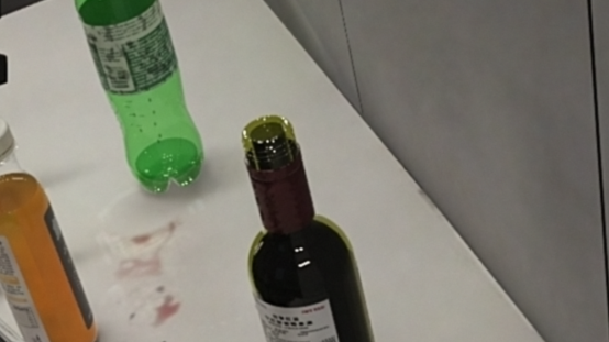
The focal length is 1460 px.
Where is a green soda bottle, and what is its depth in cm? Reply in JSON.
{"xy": [157, 119], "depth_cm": 111.8}
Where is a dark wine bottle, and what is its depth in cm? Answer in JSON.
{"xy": [307, 250], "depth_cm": 79.7}
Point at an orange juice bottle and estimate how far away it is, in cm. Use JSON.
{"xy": [58, 301], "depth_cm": 100.8}
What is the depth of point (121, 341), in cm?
104.7
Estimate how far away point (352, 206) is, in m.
1.090
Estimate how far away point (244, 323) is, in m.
1.024
